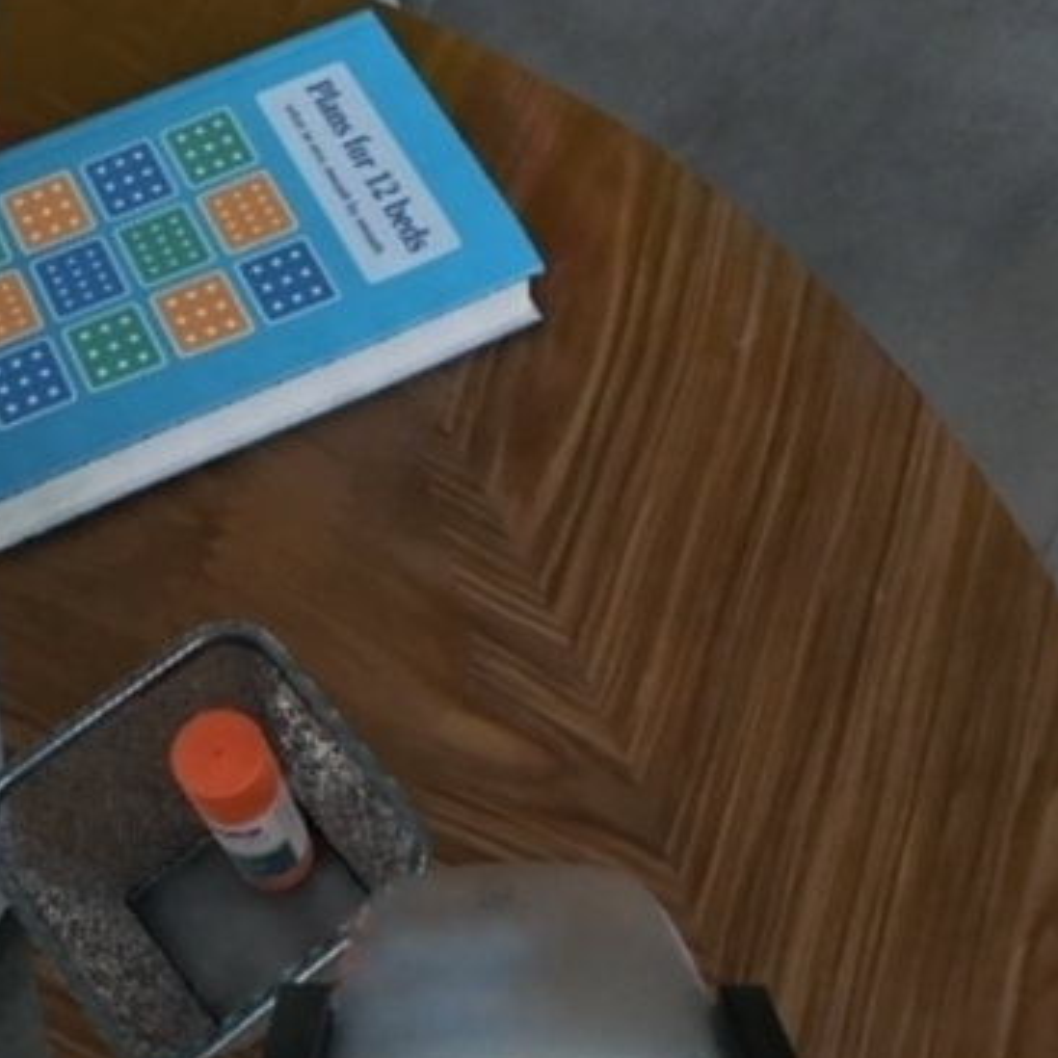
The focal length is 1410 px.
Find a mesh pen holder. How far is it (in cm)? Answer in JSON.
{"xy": [209, 952], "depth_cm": 47.3}
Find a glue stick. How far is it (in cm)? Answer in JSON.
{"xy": [273, 857], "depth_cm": 44.6}
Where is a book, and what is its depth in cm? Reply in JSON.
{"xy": [154, 302], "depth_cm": 53.3}
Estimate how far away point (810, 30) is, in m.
1.198
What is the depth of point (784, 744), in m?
0.500
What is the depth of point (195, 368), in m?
0.519
